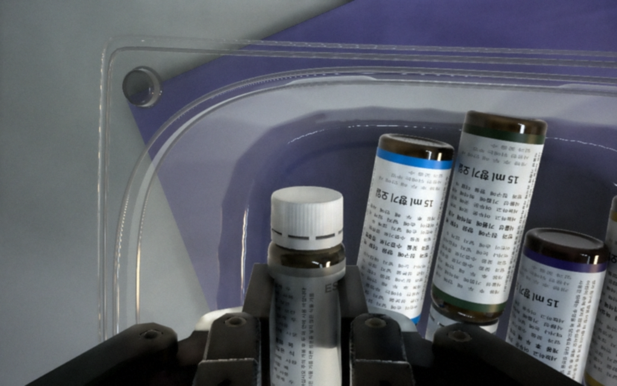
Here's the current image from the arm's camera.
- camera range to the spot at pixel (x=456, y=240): 0.162 meters
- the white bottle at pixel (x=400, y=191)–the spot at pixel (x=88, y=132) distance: 0.130 meters
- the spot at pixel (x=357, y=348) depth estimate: 0.116 meters
